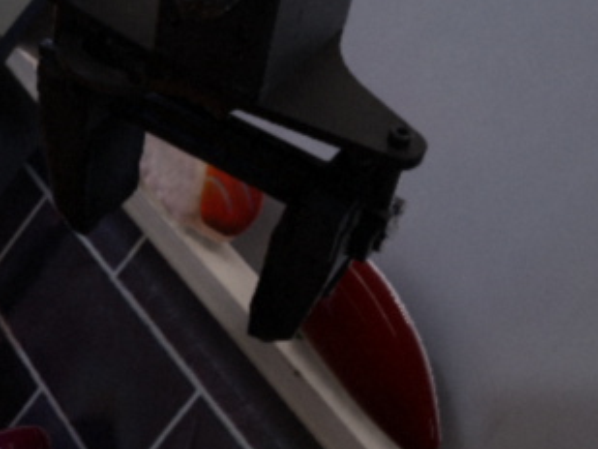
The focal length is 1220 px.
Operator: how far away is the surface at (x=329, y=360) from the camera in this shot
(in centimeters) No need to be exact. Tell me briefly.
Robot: Depth: 33 cm.
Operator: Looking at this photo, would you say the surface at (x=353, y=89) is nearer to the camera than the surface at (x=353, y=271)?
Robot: yes
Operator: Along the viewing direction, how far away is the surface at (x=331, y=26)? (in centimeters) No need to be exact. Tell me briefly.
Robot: 29 cm, roughly.
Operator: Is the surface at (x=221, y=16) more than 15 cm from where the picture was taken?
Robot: yes
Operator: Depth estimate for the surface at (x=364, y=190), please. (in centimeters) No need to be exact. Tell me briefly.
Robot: Looks like 27 cm.
